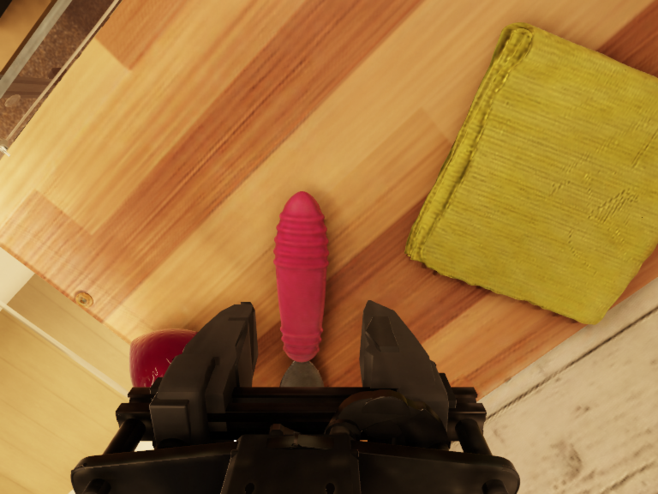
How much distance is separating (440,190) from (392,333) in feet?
0.243

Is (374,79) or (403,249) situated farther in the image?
(403,249)

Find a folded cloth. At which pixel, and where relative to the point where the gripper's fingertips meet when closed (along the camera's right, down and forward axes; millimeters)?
[578, 228], offset (116, -40, 22)

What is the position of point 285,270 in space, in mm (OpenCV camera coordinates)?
(-19, 10, 169)

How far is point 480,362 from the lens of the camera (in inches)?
8.03

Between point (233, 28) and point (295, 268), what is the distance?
9.6 cm

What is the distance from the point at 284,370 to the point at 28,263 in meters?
0.132

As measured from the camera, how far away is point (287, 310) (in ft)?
0.577

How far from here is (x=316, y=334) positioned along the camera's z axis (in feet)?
0.598

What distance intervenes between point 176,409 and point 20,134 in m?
0.143

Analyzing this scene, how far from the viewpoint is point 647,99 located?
15.2 centimetres

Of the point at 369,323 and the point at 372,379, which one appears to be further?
the point at 369,323

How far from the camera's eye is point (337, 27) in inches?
5.90

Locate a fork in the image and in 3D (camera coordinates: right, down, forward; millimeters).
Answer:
(297, 288), at (-14, 18, 170)

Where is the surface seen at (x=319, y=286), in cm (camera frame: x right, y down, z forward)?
(-0.4, 1.7, 17.2)

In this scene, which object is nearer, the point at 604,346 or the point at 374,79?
the point at 374,79

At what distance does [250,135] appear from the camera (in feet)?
0.537

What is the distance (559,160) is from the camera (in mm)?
160

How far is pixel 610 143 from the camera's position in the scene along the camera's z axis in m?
0.158
